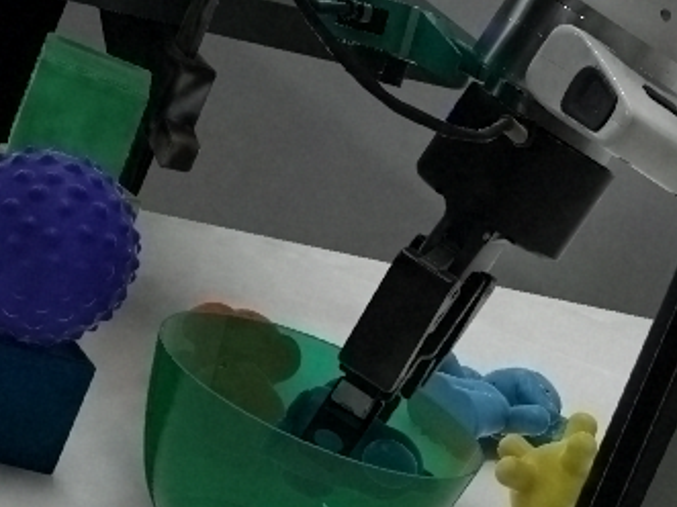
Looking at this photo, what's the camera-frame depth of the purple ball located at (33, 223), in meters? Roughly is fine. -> Around 2.1 m.
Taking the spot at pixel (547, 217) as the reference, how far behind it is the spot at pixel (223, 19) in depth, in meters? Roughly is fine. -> The spot at pixel (223, 19) sits 0.6 m further back.
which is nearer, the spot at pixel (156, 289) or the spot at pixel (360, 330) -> Closer: the spot at pixel (360, 330)
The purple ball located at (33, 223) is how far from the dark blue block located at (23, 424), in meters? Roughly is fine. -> ~0.1 m
